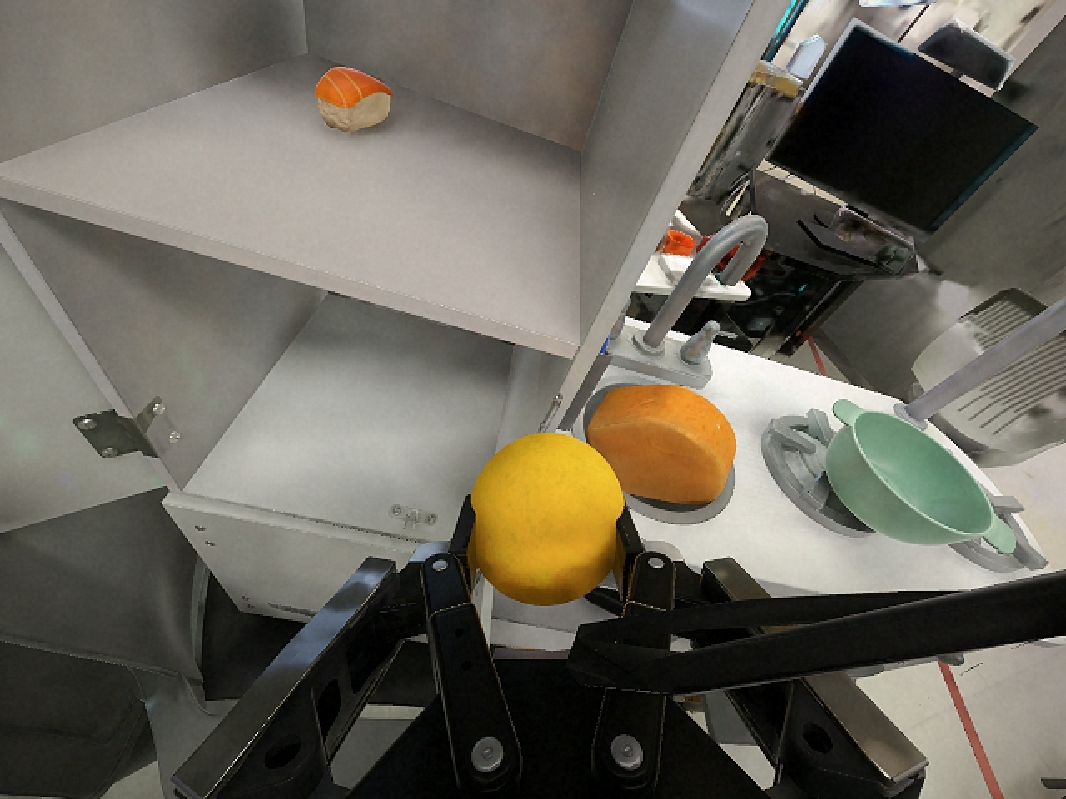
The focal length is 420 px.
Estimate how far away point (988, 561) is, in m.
0.40
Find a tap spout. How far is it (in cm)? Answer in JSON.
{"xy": [752, 242], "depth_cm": 40.7}
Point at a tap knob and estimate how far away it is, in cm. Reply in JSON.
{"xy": [703, 338], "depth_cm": 44.1}
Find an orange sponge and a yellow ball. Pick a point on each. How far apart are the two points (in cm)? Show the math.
Orange sponge: pixel (658, 443), depth: about 34.9 cm
Yellow ball: pixel (545, 520), depth: about 14.1 cm
Gap across the image: about 10.0 cm
Depth gap = 34.9 - 14.1 = 20.8 cm
Total distance = sqrt(gap across the image^2 + depth gap^2) = sqrt(10.0^2 + 20.8^2) = 23.1 cm
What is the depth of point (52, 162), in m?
0.17
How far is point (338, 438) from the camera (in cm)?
39.8
